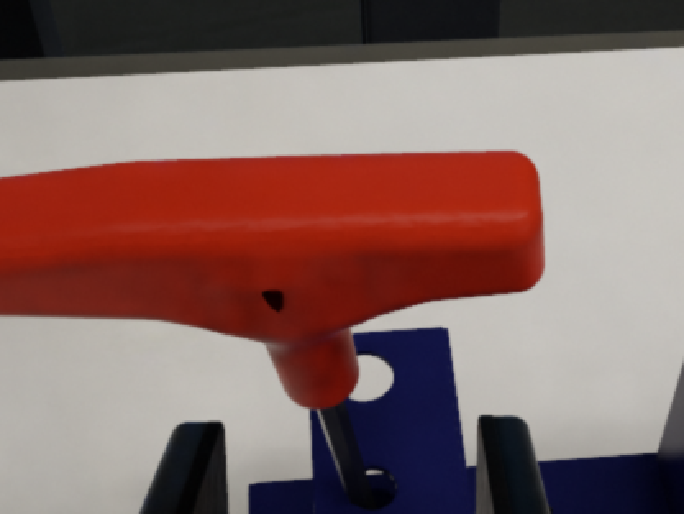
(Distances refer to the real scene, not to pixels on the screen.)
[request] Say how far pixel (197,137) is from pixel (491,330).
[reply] Around 107 millimetres.
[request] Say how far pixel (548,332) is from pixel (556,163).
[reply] Around 59 millimetres.
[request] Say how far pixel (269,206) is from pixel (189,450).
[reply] Around 35 millimetres.
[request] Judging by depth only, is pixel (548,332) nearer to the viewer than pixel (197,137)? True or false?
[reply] true
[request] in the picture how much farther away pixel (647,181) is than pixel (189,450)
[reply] Roughly 191 millimetres.
